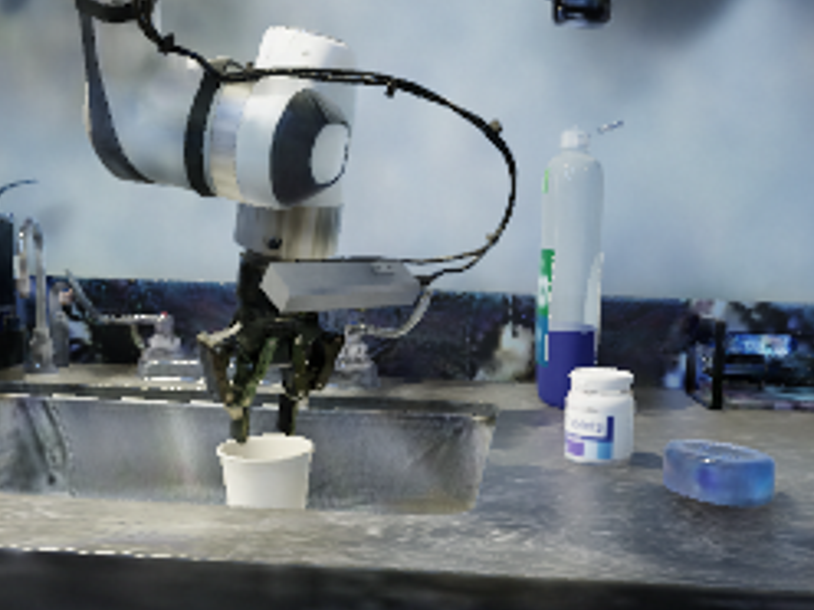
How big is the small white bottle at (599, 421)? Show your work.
Physical size ≈ 5.0 cm
Edges: (599, 394), (599, 465)
Apparent size = 465 - 394 = 71 px
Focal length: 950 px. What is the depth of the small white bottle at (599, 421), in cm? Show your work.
Distance from the camera = focal length × physical size / apparent size = 950 × 5.0 / 71 = 66.9 cm
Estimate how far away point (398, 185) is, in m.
1.061
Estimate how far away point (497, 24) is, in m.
1.035
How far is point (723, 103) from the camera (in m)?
1.025
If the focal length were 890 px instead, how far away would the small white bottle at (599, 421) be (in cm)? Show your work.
Distance from the camera = focal length × physical size / apparent size = 890 × 5.0 / 71 = 62.7 cm
